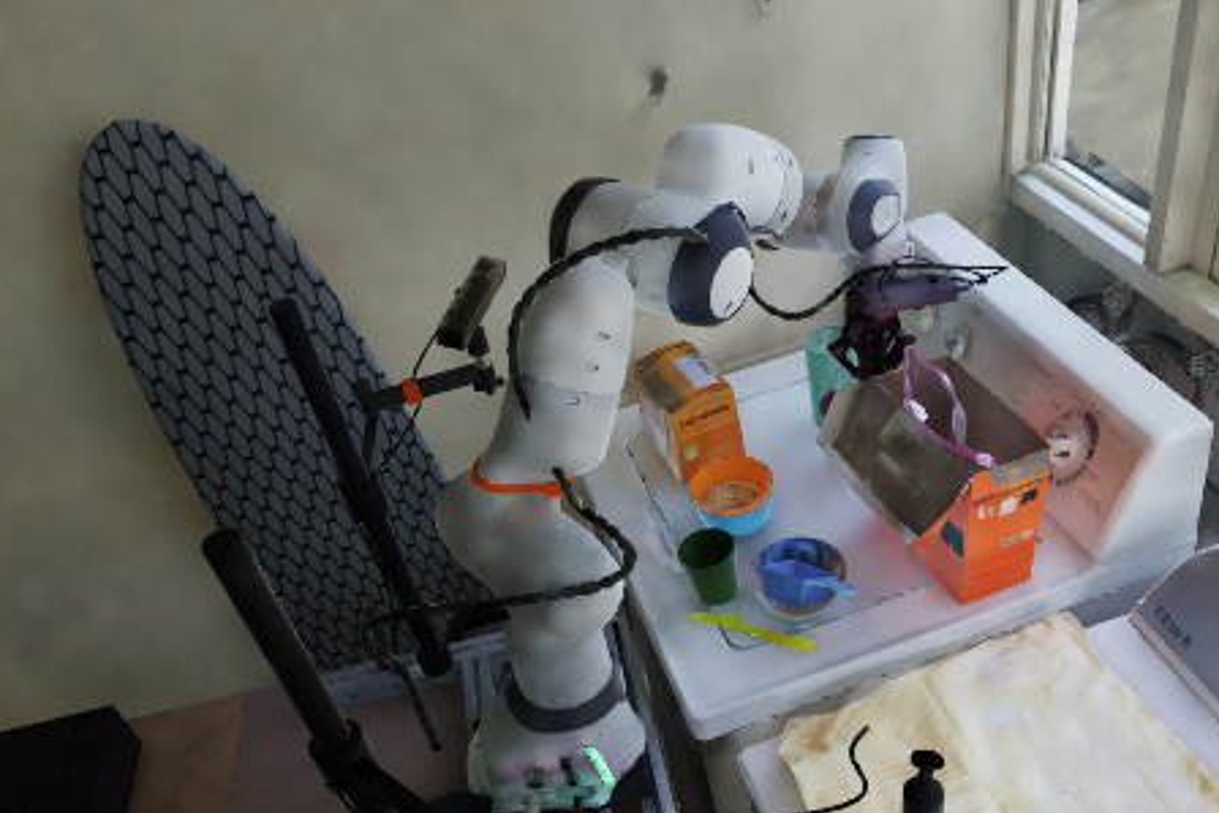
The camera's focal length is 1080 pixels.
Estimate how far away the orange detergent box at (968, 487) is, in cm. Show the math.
True size: about 30.6 cm
Edges: (868, 377), (1033, 558)
Size in pixels = sqrt((1033 - 868)^2 + (558 - 377)^2) = 245 px
Distance = focal length * true size / size in pixels = 1080 * 30.6 / 245 = 134.9 cm
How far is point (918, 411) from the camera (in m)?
1.330
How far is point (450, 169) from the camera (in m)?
1.550
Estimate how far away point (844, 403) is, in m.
1.396
